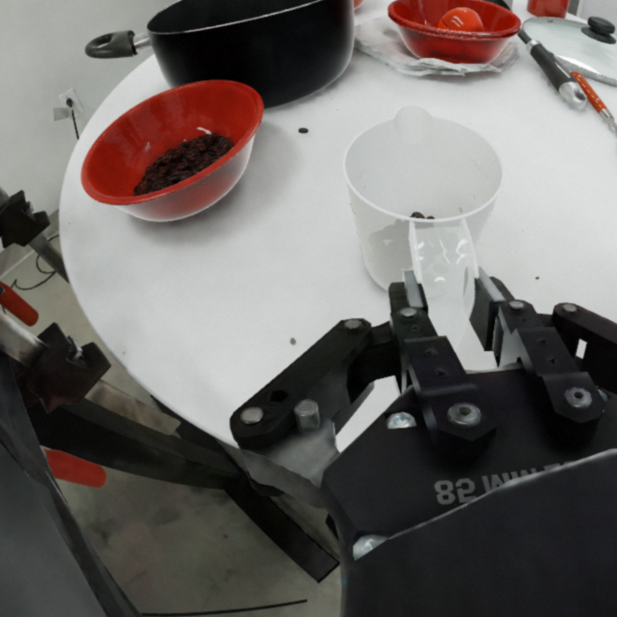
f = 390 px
**If I'm looking through this camera, how far away is the black cooking pot at (x=287, y=51)? [mm] Format: JSON**
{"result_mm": 303}

**Who is nearer to the camera, the red bowl at (x=186, y=103) or the translucent measuring cup at (x=449, y=179)? Format: JSON**
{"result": "translucent measuring cup"}

**what is distance of the spot at pixel (x=589, y=175) to the camera
[mm] Format: JSON**
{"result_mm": 260}

